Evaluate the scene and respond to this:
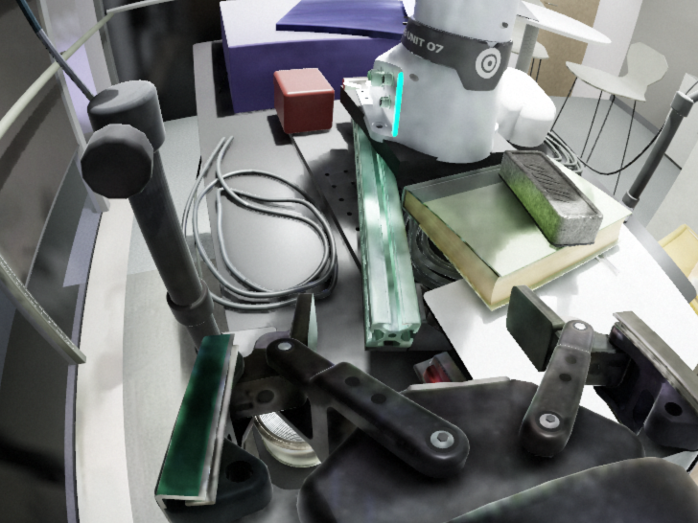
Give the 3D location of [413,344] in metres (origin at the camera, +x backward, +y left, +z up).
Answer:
(-0.315, -0.055, -0.071)

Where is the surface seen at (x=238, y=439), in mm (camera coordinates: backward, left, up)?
(-102, 33, -54)

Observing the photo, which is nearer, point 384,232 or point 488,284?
point 488,284

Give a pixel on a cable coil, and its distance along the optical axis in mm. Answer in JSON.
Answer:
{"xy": [312, 284], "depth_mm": 348}

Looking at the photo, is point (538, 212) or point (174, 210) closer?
point (174, 210)

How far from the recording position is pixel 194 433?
0.232ft

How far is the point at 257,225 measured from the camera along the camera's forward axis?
1.339 ft

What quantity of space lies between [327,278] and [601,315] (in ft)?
0.86

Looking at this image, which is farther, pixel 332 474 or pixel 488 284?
pixel 488 284

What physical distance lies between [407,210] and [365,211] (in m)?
0.04

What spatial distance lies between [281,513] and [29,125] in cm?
155.6

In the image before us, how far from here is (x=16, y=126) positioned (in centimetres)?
87.4

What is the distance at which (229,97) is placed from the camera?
0.61 metres

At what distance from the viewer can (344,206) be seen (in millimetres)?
425

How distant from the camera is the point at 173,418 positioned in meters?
1.13

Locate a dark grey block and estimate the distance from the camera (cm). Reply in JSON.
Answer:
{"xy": [558, 213], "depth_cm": 27.0}

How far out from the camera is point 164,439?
107.5 cm

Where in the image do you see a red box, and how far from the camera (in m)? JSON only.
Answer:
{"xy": [297, 91], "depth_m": 0.472}

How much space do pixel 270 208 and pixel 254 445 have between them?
0.98 meters

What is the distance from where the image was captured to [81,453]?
0.97m
